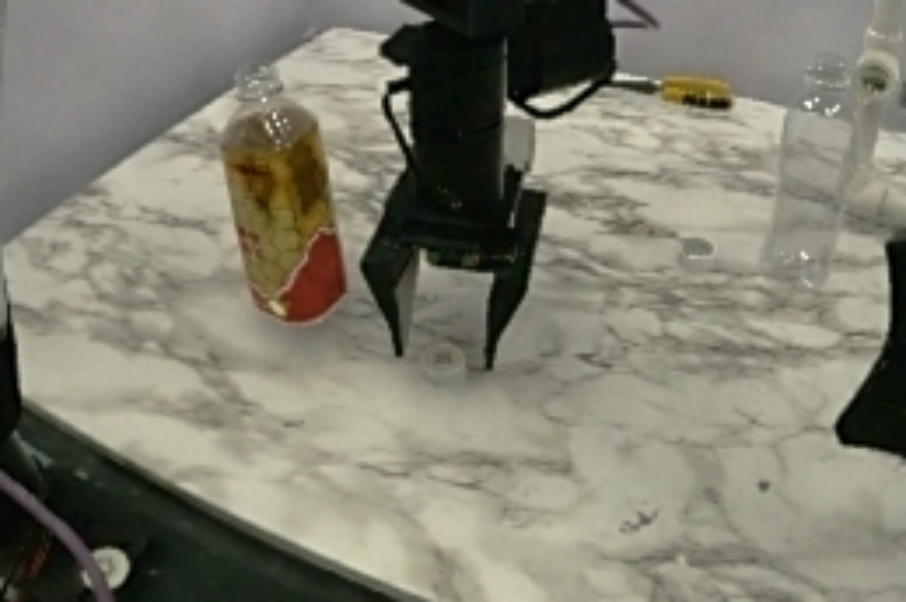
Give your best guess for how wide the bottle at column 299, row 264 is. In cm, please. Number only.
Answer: 6.8
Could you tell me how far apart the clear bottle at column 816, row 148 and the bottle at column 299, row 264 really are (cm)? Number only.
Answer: 36.5
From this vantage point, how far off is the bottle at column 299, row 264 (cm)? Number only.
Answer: 50.1
